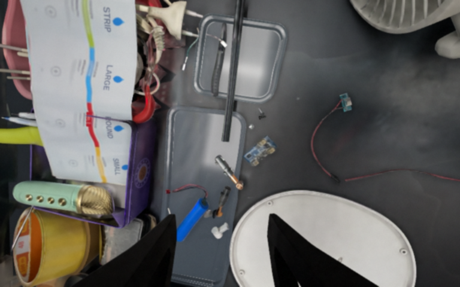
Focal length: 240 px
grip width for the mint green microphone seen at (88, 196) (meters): 0.033
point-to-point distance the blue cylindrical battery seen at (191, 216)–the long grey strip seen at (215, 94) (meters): 0.158
